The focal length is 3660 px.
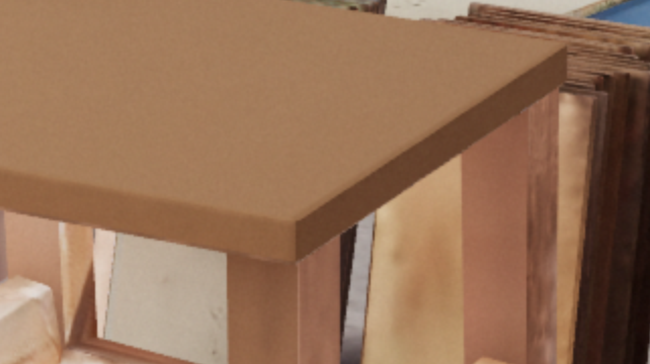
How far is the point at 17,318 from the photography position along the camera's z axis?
174.9 centimetres

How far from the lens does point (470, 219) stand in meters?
1.664

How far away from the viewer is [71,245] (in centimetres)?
177.6

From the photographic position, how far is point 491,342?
167.7 centimetres

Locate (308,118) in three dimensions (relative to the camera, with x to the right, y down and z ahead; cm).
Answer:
(-0.7, -2.7, 153.2)

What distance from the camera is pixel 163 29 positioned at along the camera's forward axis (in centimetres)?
164.9

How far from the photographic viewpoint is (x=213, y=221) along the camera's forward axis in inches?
56.43

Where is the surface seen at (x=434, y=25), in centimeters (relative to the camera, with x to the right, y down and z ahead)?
(4.9, -7.1, 165.5)

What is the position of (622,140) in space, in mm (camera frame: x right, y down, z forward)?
(147, -21, 1808)

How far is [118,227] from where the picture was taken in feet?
4.776

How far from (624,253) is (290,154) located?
0.368 metres

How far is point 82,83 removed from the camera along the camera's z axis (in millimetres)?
1575

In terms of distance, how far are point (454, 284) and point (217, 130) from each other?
313 mm

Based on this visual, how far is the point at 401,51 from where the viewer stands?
5.308ft
